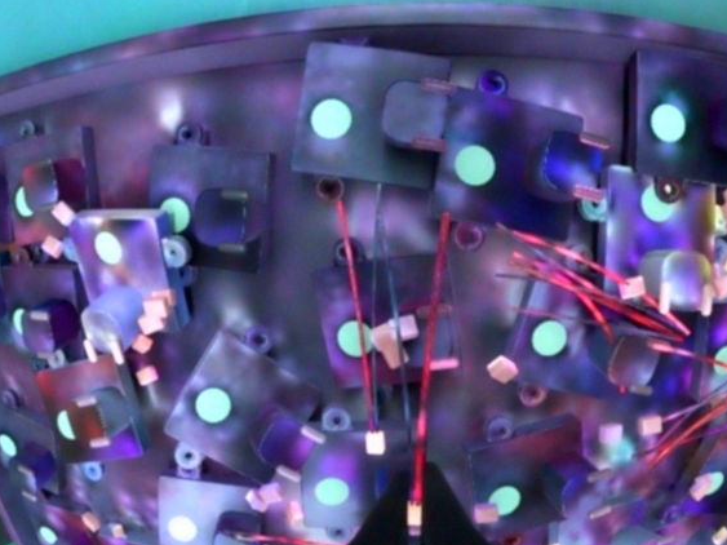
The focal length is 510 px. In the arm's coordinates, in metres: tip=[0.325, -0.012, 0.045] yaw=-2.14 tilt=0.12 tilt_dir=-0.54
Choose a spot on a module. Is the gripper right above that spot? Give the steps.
Module: pixel (26, 462)
Going straight down, the gripper lands at: (417, 396)
Gap right in the picture ~ -0.147 m
Gap up in the picture ~ -0.028 m
Picture right, in the arm's axes = (cos(yaw), sin(yaw)) = (cos(-2.14), sin(-2.14)) = (-0.539, -0.842)
Picture up, in the arm's axes = (-sin(yaw), cos(yaw)) = (0.842, -0.539)
Move = gap right * picture right + gap up * picture up = -0.147 * (-0.539, -0.842) + (-0.028) * (0.842, -0.539) = (0.056, 0.139) m
Target = tip + move = (0.325, -0.012) + (0.056, 0.139) = (0.381, 0.127) m
Distance to move = sqrt(0.056**2 + 0.139**2) = 0.150 m
Lined up (within 0.02 m)? 0.150 >= 0.02, so no
